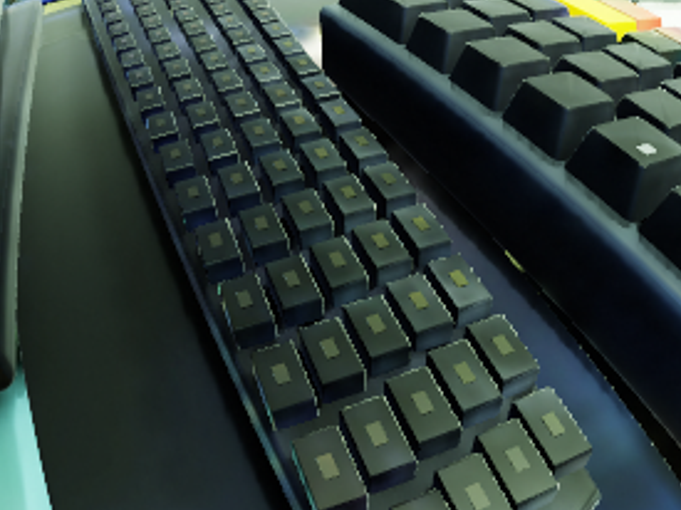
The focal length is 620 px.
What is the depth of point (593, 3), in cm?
15.7
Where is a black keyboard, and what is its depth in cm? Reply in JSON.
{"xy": [496, 466], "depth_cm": 6.9}
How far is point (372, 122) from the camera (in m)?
0.165
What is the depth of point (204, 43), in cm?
16.6
